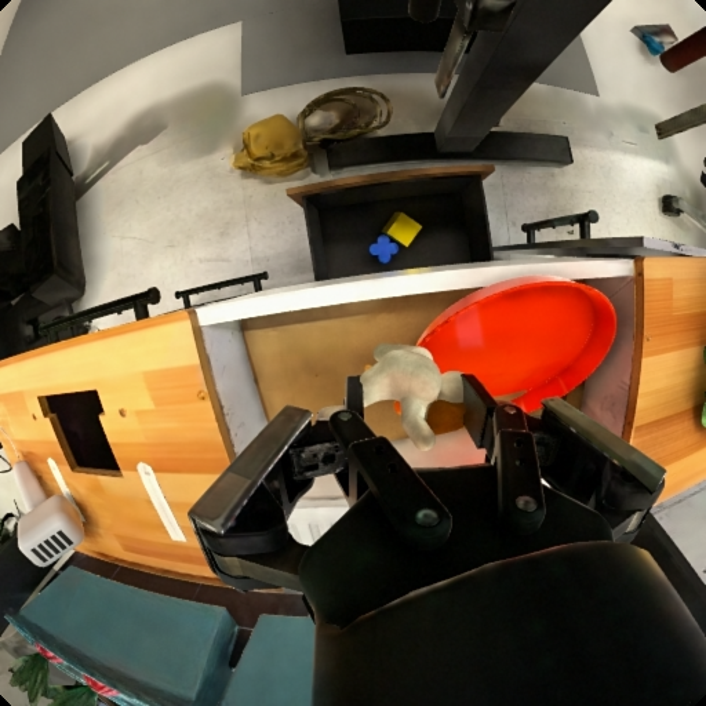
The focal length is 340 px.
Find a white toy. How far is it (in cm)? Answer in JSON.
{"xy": [421, 399], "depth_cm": 15.0}
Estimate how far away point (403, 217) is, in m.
0.491
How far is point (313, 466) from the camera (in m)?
0.117
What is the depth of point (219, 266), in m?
0.769
